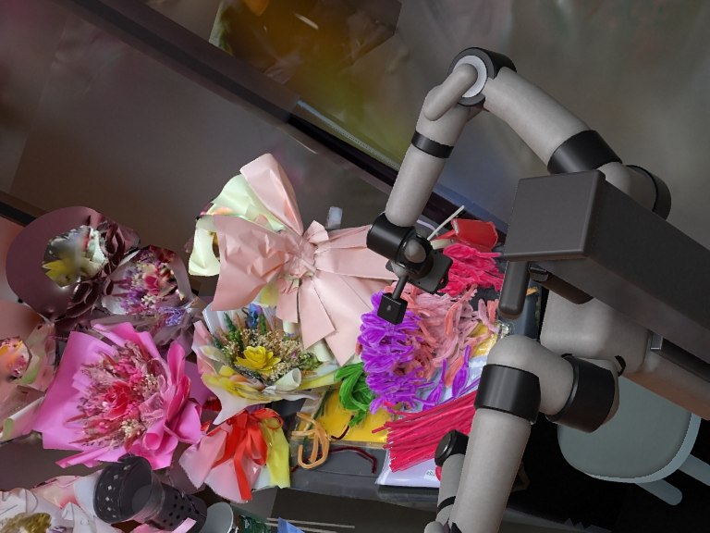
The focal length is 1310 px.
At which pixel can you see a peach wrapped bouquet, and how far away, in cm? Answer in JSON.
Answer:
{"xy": [340, 276], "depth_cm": 279.0}

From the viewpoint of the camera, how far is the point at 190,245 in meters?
2.85

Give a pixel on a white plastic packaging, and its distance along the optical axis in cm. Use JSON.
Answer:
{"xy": [410, 477], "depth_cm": 260.6}

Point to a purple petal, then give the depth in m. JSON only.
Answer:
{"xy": [373, 334], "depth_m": 2.645}

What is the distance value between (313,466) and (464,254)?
590mm

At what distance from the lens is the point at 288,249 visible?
2780 mm

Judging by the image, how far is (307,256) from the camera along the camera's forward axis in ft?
9.21

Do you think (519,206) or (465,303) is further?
(465,303)

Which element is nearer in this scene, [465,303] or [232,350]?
[465,303]

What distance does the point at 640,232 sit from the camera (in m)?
1.62

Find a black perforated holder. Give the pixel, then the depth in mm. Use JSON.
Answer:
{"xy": [116, 497], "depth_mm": 3048}

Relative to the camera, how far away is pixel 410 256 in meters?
2.02

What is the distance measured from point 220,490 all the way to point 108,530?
27.6 centimetres

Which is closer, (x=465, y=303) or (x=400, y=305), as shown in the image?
(x=400, y=305)

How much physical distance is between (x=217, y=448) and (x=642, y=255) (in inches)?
62.76

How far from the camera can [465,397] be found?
2.55 metres

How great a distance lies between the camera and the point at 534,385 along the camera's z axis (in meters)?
1.76

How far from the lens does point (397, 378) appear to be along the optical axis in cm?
267.5

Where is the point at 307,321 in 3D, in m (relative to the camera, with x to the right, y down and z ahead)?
(-0.103, 0.119, 2.812)

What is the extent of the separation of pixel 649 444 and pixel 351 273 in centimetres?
75.0

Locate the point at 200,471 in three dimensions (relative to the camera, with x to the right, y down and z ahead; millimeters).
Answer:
(-358, 473, 3017)
